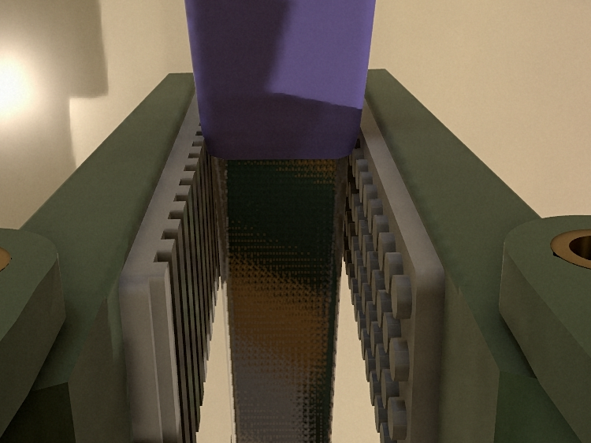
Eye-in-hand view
<question>Is point <32, 161> nearer the camera than point <236, 271>, or is it the reverse?</question>
<answer>point <236, 271></answer>
<question>point <518, 181> vs point <224, 88>, which is further away</question>
<answer>point <518, 181></answer>
<question>Where along the depth axis is point <253, 391>, counting from the camera?</question>
<answer>about 112 millimeters</answer>
<question>Give an estimate of the distance between point <317, 213> and point <253, 391>.</question>
<answer>about 30 millimeters</answer>
<question>Could you tell me how far apart point <236, 271> and point <32, 161> really are?</question>
<answer>about 78 millimeters</answer>
<question>distance point <224, 88> and point <169, 91></question>
<answer>about 24 millimeters</answer>
<question>Give me the depth of point <169, 91>.</question>
<answer>about 106 millimeters</answer>
